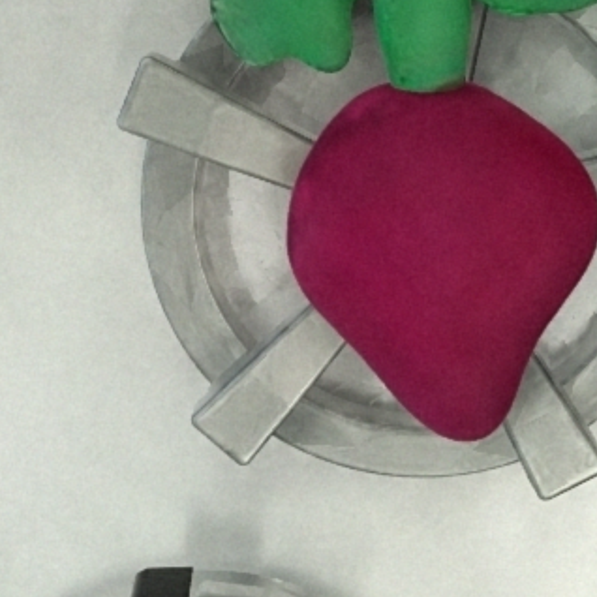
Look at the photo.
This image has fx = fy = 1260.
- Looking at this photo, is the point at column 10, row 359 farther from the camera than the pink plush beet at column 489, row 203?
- Yes.
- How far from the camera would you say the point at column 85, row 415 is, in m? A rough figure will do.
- It's roughly 0.32 m from the lens.
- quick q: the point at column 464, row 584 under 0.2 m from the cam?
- No.
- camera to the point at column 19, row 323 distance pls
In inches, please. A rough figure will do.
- That's 12 in.
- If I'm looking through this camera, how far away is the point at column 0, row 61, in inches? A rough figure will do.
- 12 in or so.
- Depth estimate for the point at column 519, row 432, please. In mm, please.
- Roughly 286 mm from the viewpoint.
